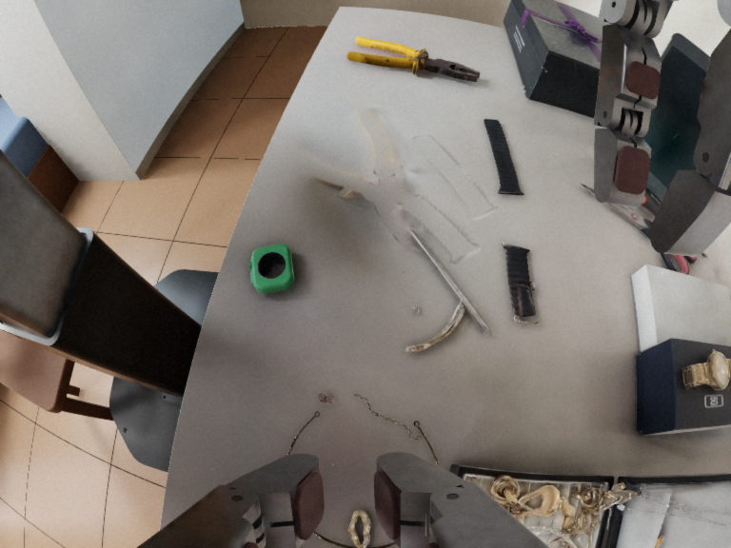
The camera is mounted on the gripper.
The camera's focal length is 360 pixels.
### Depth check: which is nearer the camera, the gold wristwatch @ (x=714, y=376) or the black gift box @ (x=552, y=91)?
the gold wristwatch

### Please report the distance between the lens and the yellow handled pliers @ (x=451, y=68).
48.3cm

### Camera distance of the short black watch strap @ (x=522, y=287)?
33.2cm

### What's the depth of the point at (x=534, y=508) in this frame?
23.1cm

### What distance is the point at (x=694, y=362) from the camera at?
24.3cm

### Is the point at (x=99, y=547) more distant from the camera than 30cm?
yes

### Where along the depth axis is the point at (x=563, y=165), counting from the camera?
41.6cm

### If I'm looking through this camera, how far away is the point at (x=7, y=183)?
19.7cm

